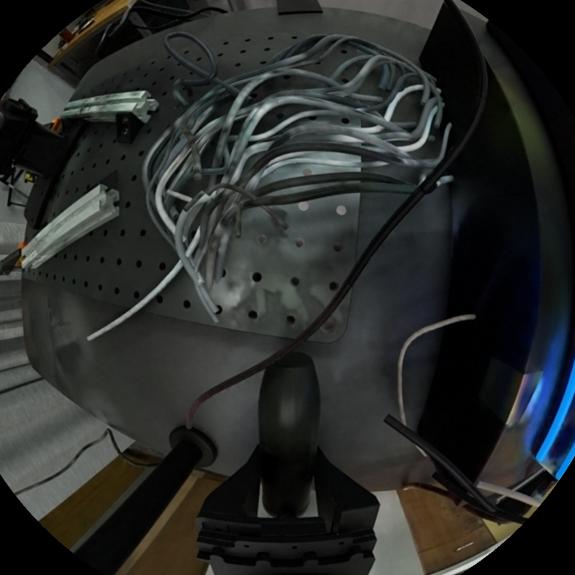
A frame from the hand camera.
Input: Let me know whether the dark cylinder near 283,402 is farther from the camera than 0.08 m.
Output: yep
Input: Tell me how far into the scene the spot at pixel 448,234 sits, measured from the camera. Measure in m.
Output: 0.154 m from the camera.
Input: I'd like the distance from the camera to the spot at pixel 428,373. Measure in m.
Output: About 0.160 m.
